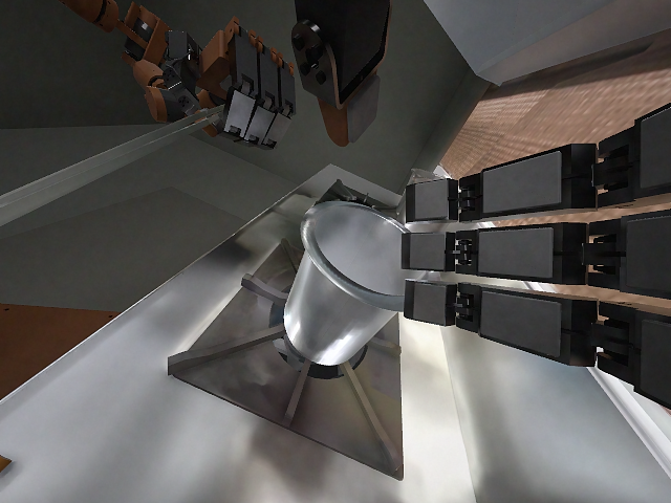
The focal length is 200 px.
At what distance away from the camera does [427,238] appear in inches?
5.75

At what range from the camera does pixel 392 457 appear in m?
0.283

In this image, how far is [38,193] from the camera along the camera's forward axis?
4.29 inches

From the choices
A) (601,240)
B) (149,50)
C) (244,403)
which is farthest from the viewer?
(149,50)

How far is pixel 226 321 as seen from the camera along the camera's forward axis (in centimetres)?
36.5

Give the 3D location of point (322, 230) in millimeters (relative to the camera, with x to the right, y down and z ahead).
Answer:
(-23, -38, 352)

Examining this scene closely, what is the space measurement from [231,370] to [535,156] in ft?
1.355

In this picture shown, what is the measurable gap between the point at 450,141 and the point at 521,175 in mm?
1737

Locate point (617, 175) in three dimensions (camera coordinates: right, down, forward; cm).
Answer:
(12.4, -3.3, 8.8)

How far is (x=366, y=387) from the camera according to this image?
1.188 feet

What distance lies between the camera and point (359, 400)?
336 mm

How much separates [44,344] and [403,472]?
1.144 meters

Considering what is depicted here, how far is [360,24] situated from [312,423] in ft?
1.336

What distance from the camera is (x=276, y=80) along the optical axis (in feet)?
1.088

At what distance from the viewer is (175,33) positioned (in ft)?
1.044

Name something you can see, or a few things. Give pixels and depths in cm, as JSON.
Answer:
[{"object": "burner grate", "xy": [242, 331], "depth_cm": 36.1}]

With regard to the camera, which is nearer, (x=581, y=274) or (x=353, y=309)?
(x=581, y=274)

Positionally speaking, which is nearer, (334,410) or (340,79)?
(340,79)
